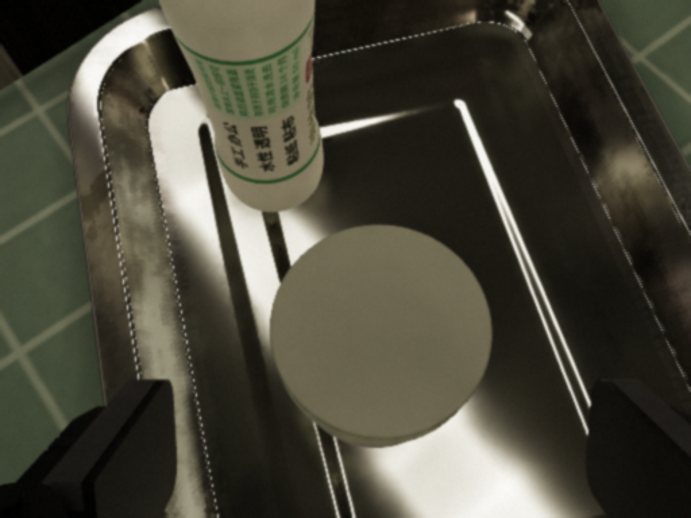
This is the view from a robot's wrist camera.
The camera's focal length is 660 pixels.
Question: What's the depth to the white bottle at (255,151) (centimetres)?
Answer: The depth of the white bottle at (255,151) is 18.2 centimeters.

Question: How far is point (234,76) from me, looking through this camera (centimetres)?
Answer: Looking through the camera, point (234,76) is about 15.0 centimeters away.

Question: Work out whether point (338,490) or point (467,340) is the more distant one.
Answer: From the camera's viewpoint, the farther of point (338,490) and point (467,340) is point (338,490).

